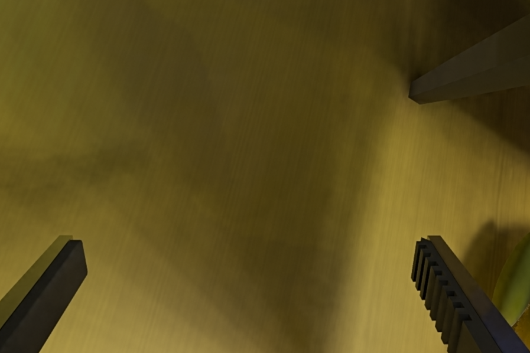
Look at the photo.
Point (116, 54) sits 245 millimetres from the camera.
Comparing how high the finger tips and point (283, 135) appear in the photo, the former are lower.
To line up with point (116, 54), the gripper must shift left.
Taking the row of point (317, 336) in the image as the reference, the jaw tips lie above it.
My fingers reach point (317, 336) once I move 37 millimetres to the right, 132 millimetres down and 115 millimetres forward.
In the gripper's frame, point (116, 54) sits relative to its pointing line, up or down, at 35 millimetres up.
